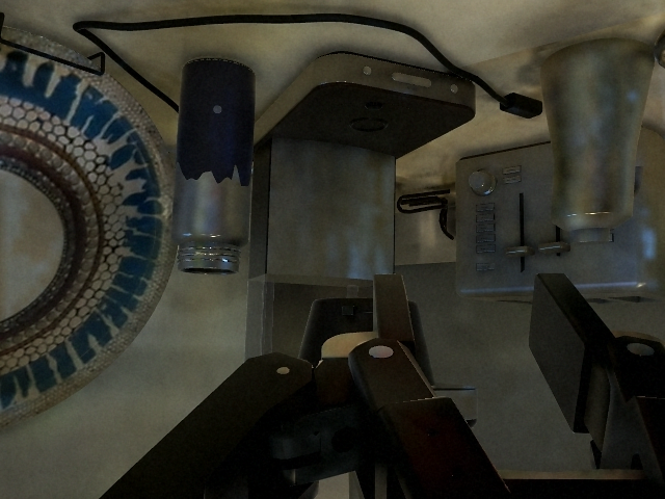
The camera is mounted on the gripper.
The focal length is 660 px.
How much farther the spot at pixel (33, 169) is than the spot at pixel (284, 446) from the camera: 0.517 m.
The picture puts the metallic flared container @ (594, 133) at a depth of 0.564 m.
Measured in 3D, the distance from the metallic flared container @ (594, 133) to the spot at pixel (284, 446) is 0.522 m.
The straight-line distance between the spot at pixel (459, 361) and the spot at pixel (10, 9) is 0.910 m.
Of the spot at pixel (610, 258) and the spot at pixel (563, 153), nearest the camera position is the spot at pixel (563, 153).
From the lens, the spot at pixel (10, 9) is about 0.543 m away.
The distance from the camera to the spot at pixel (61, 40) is 0.595 m.
